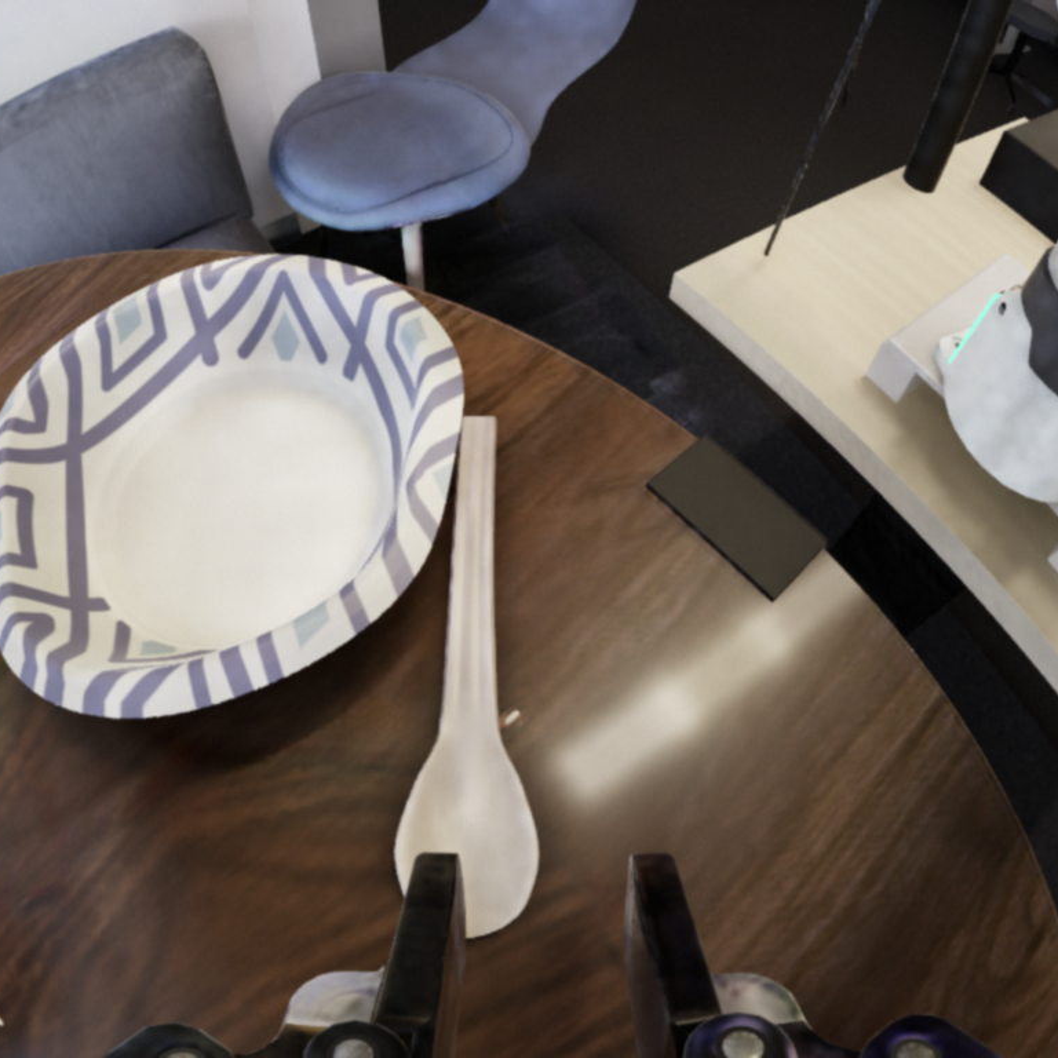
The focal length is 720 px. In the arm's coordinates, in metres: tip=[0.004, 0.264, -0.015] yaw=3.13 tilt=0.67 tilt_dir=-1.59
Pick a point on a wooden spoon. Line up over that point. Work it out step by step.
Wooden spoon: pixel (473, 787)
Spot straight below the gripper: (538, 892)
Offset right in the picture ≈ -0.016 m
Offset up in the picture ≈ 0.026 m
Picture right, in the arm's axes = (cos(yaw), sin(yaw)) = (cos(3.13), sin(3.13)) = (-1.000, 0.012)
Picture up, in the arm's axes = (-sin(yaw), cos(yaw)) = (-0.012, -1.000)
Move = offset right · picture right + offset up · picture up = -0.016 · (-1.000, 0.012) + 0.026 · (-0.012, -1.000) = (0.016, -0.026) m
Target = tip + move = (0.004, 0.264) + (0.016, -0.026) = (0.020, 0.238) m
Length of the move = √(0.016² + (-0.026)²) = 0.031 m
Lined up before moving (within 0.02 m)? 0.031 ≥ 0.02, so no
